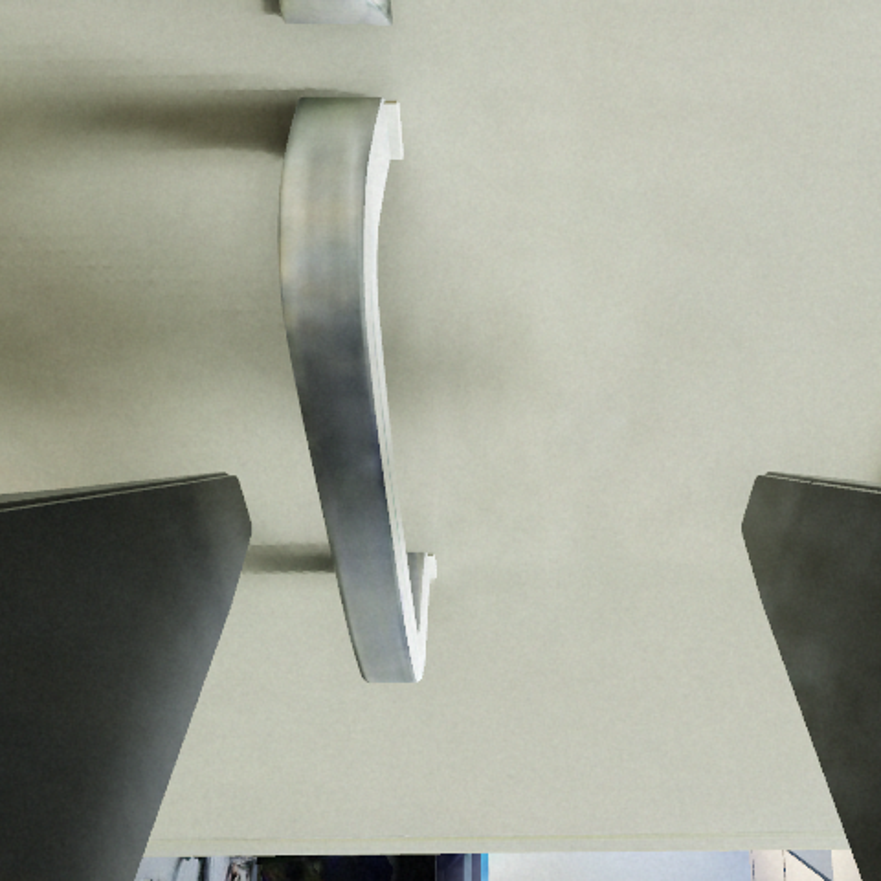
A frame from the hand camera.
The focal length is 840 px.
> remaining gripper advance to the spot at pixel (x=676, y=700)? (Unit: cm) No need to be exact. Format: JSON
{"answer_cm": 2}
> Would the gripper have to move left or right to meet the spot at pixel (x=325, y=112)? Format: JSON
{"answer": "left"}
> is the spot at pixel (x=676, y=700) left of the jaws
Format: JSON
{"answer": false}
